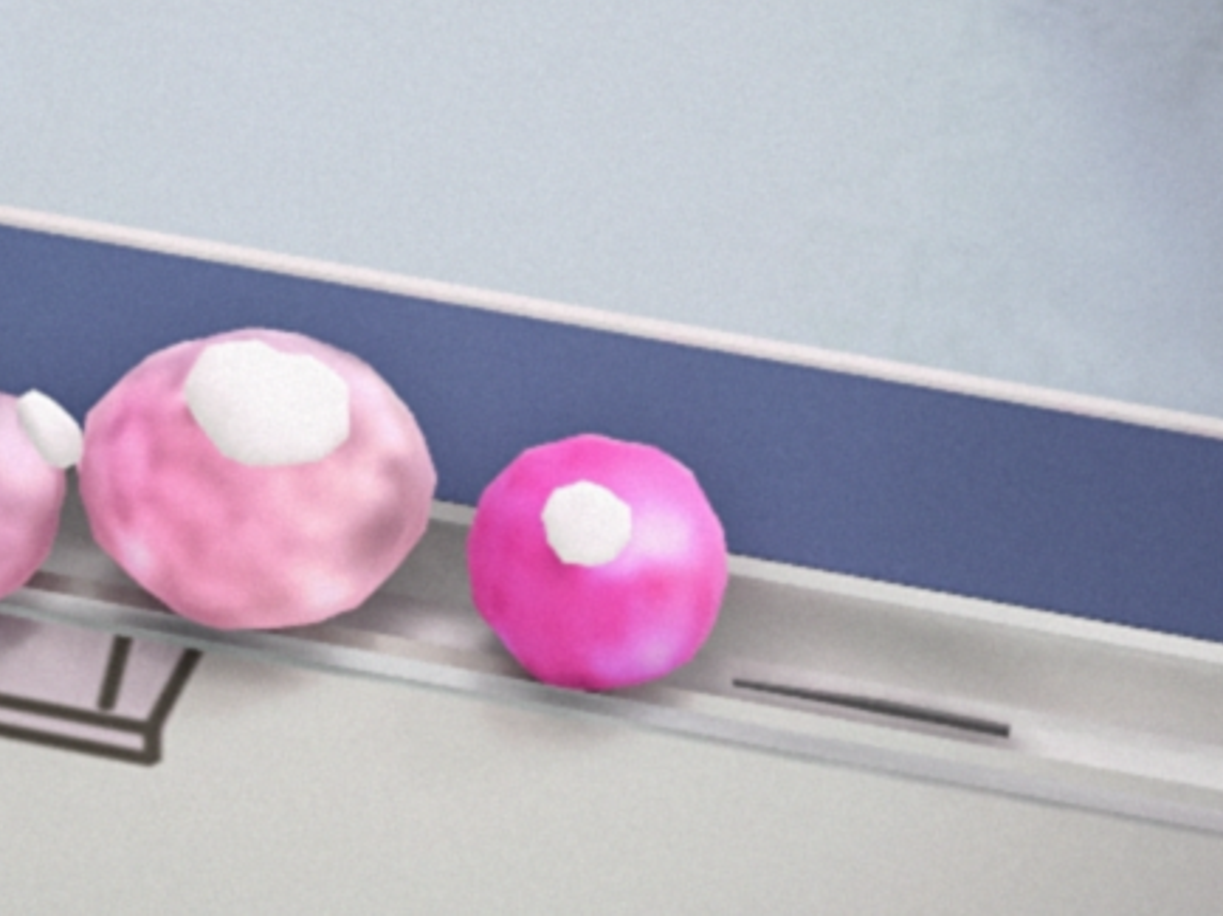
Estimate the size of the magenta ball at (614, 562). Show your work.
Actual span ≈ 2.6 cm
Edges: (467, 562), (726, 562)
Span in the image = 726 - 467 = 259 px
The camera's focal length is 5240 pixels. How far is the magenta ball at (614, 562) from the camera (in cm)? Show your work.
Depth = focal length · actual span / span in the image = 5240 · 2.6 / 259 = 52.6 cm
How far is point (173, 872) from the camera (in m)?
0.507
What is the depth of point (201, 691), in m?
0.523
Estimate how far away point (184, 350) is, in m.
0.526
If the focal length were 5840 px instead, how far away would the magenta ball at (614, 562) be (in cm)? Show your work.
Depth = focal length · actual span / span in the image = 5840 · 2.6 / 259 = 58.6 cm
